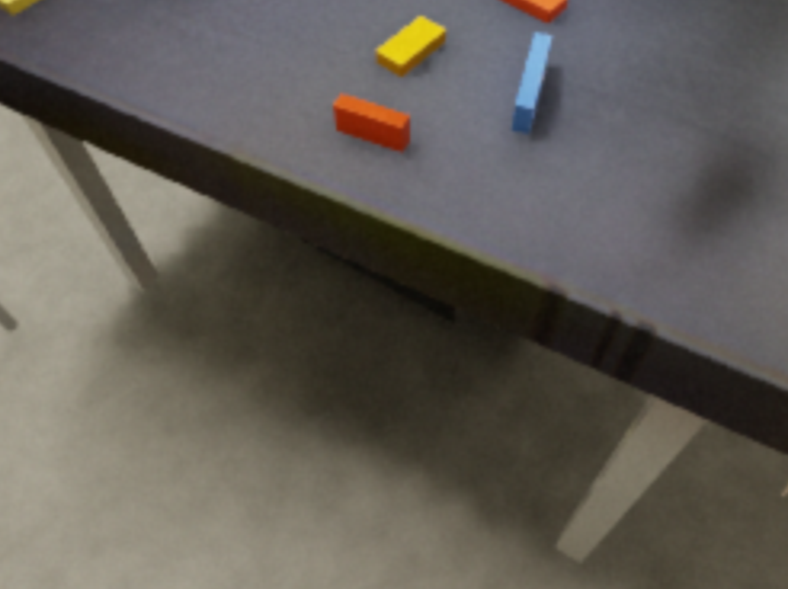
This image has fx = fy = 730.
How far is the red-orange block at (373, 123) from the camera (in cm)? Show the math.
Actual size ≈ 6.2 cm
Edges: (333, 110), (409, 135)
Size in pixels = √((409 - 333)² + (135 - 110)²) = 80 px
Distance = focal length · actual size / size in pixels = 730 · 6.2 / 80 = 56.6 cm
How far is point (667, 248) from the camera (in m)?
0.495
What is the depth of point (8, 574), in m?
1.078
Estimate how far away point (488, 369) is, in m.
1.236
